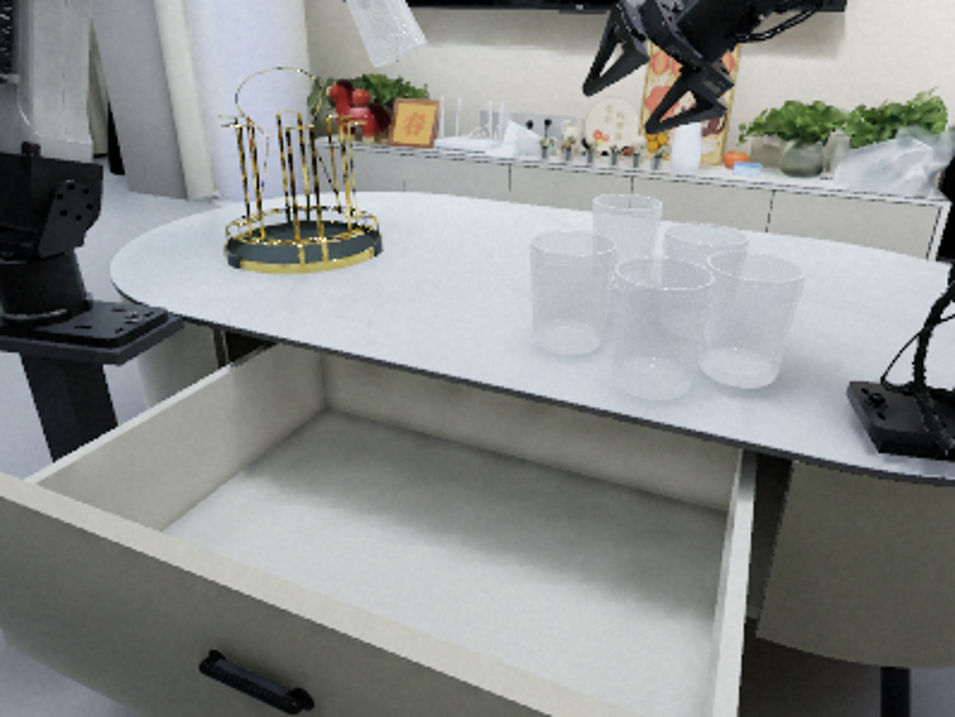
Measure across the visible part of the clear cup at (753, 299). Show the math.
Actual size ≈ 12.1 cm
Endpoints: (746, 388), (757, 251)
Size in pixels = sqrt((757 - 746)^2 + (388 - 251)^2) = 137 px
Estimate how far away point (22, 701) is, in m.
0.648
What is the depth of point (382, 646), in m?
0.317
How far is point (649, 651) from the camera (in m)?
0.478
